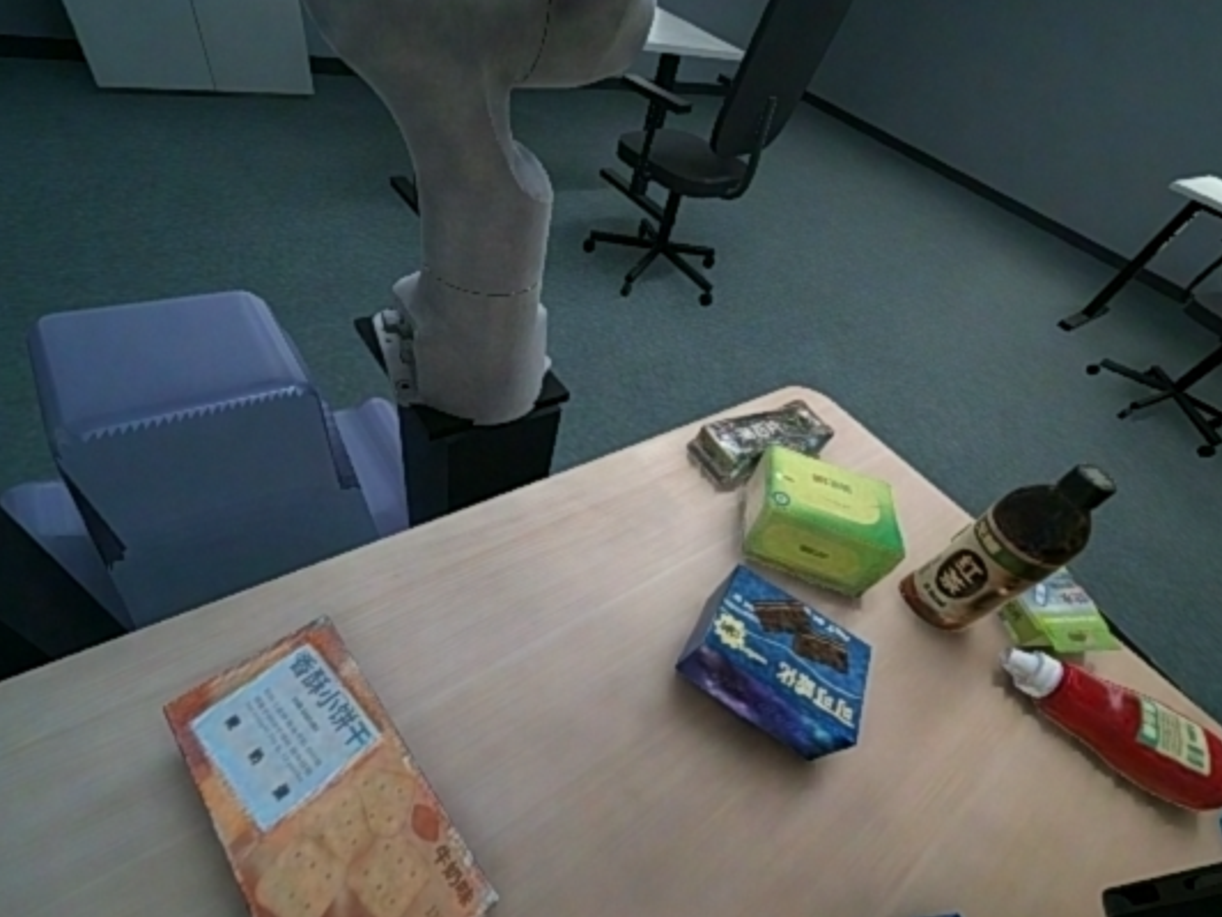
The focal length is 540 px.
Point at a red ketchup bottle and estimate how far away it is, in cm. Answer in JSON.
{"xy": [1181, 750], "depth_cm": 44.6}
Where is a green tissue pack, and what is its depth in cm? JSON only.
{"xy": [823, 527], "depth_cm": 48.6}
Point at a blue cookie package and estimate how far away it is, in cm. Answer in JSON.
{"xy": [752, 621], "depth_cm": 42.2}
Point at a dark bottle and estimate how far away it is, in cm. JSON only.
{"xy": [970, 587], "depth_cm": 48.5}
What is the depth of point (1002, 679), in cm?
51.0
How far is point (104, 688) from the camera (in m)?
0.353
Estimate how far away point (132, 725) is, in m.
0.344
